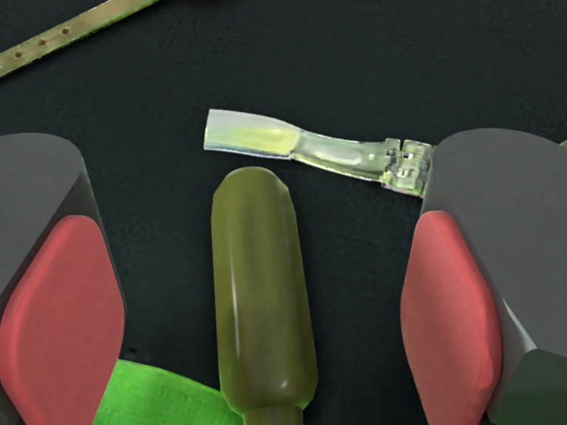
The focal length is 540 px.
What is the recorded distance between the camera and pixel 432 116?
177mm

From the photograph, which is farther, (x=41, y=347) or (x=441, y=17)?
(x=441, y=17)

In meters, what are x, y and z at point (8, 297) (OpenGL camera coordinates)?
(-0.035, -0.011, -0.069)

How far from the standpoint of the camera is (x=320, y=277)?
0.493ft

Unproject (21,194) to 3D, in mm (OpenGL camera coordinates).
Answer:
(-40, 3, -83)

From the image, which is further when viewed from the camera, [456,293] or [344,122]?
[344,122]

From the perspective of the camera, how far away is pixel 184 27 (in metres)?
0.196

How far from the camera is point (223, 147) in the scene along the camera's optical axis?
0.551 ft

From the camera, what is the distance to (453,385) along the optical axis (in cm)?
7.8

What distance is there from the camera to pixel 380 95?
0.593ft

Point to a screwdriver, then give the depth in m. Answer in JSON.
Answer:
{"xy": [253, 238], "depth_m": 0.131}

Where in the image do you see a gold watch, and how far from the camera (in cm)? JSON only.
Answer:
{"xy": [57, 41], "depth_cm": 18.9}

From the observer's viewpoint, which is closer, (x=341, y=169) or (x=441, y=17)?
(x=341, y=169)

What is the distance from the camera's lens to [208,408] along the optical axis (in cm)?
13.3

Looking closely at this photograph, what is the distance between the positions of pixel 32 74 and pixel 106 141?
0.134 ft

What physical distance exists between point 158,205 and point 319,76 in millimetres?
71

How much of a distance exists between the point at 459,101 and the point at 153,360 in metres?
0.126

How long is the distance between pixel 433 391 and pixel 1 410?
6.4 cm

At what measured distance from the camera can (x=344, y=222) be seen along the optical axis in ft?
0.520
